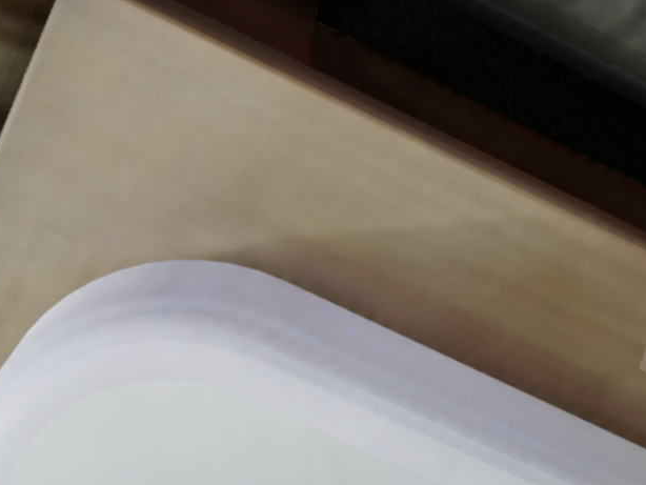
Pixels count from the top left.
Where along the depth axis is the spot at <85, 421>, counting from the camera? About 7.3 inches
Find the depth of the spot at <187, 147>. About 8.5 inches
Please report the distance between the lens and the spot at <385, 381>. About 7.6 inches
